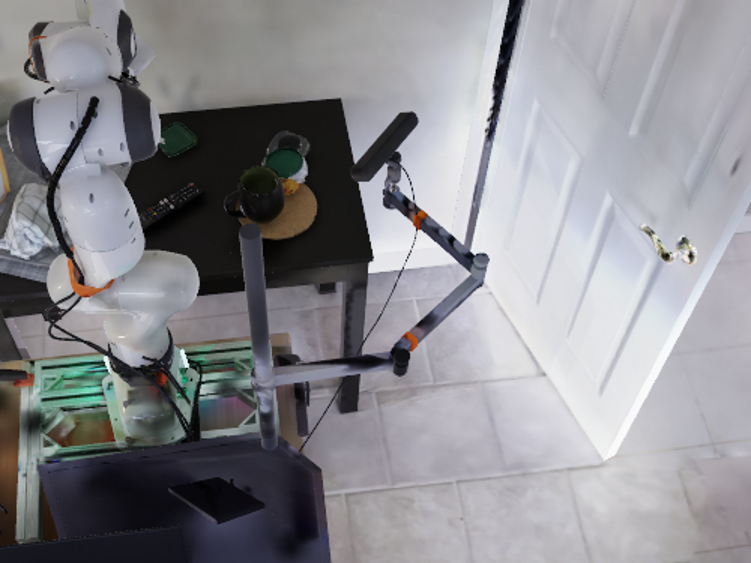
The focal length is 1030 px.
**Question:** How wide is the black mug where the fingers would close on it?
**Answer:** 0.11 m wide.

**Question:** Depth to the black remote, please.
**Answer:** Its depth is about 2.34 m.

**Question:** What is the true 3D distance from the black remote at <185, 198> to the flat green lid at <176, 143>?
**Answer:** Roughly 0.19 m in a straight line.

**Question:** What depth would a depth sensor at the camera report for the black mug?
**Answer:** Its depth is about 2.24 m.

